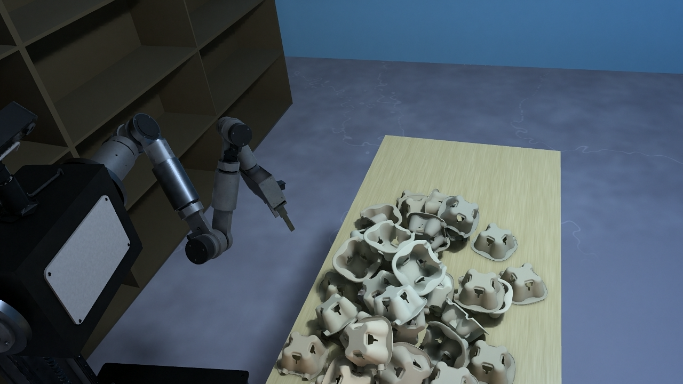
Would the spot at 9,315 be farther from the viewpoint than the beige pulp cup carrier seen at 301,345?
no
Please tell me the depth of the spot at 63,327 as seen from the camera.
approximately 89.3 cm
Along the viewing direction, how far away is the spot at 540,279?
approximately 119.6 cm
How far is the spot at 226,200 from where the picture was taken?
approximately 121.7 cm
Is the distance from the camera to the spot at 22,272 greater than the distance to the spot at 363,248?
no
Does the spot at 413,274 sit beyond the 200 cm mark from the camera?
no
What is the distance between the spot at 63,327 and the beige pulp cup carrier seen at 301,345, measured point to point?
approximately 46.6 cm
